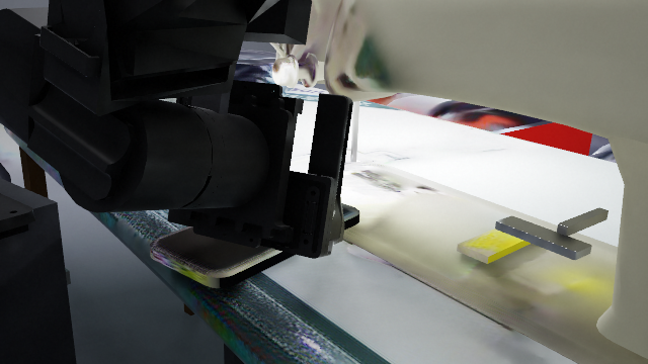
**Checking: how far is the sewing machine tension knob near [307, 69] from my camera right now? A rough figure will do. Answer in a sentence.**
I'd say 54 centimetres.

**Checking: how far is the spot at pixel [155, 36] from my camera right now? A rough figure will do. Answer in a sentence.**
I'd say 24 centimetres.

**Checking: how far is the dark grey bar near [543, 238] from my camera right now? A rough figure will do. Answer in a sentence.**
I'd say 31 centimetres.

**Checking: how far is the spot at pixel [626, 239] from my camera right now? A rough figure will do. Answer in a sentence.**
I'd say 34 centimetres.

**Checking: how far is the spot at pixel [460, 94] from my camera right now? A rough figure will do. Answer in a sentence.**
I'd say 42 centimetres.

